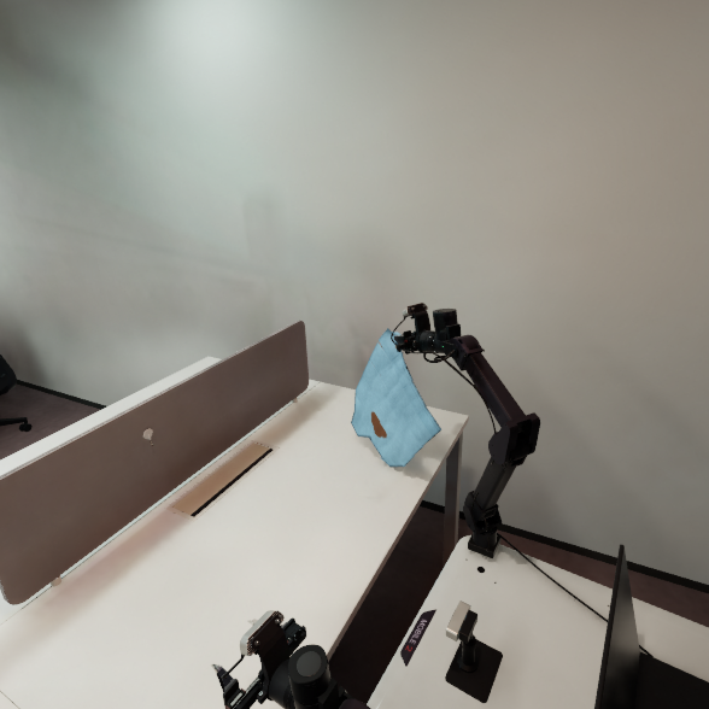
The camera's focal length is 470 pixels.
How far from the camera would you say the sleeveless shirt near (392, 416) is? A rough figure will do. 1.5 meters
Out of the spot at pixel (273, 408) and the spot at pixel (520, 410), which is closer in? The spot at pixel (520, 410)
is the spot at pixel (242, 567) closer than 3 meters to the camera Yes
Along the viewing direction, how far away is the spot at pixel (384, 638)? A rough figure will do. 1.9 meters
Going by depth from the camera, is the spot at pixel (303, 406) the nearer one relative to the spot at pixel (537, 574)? No
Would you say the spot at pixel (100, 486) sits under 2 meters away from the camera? Yes
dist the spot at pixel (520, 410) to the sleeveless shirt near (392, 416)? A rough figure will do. 0.5 meters
